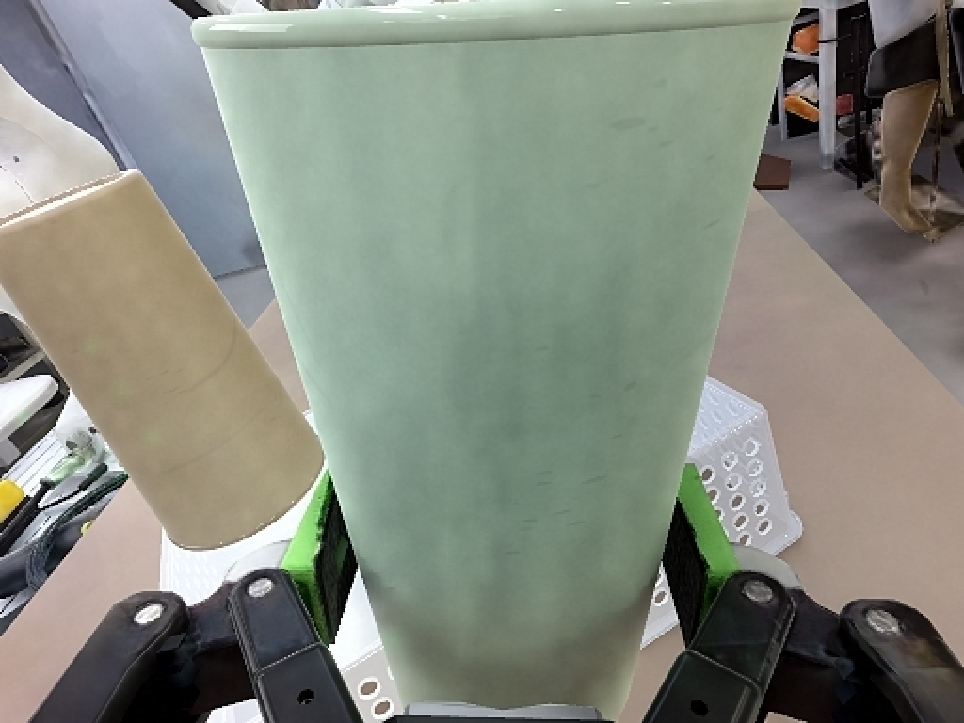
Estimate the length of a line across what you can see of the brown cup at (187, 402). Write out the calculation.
Actual span ≈ 16.1 cm
Opposite edges: (51, 197), (269, 525)
Apparent span = √((269 − 51)² + (525 − 197)²) = 394 px
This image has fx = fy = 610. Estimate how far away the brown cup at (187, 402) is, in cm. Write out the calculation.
Depth = focal length × actual span ÷ apparent span = 610 × 16.1 ÷ 394 = 24.9 cm
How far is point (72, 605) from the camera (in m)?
0.413
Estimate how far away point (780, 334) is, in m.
0.427
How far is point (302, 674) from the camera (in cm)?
9.2
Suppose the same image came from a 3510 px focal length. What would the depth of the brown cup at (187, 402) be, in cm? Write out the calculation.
Depth = focal length × actual span ÷ apparent span = 3510 × 16.1 ÷ 394 = 143.4 cm
